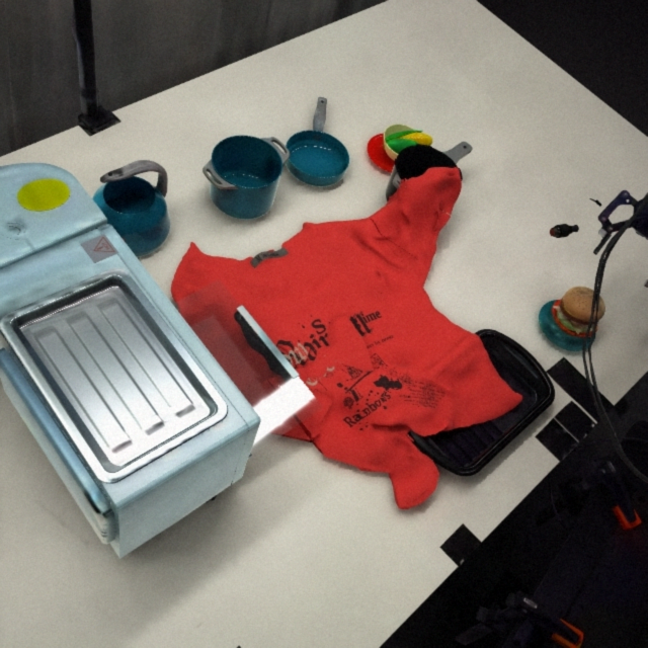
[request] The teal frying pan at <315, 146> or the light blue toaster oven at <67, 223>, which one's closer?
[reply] the light blue toaster oven
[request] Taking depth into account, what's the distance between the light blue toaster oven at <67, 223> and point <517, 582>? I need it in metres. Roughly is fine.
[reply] 1.3 metres
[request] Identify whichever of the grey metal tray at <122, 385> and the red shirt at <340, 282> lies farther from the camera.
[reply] the red shirt
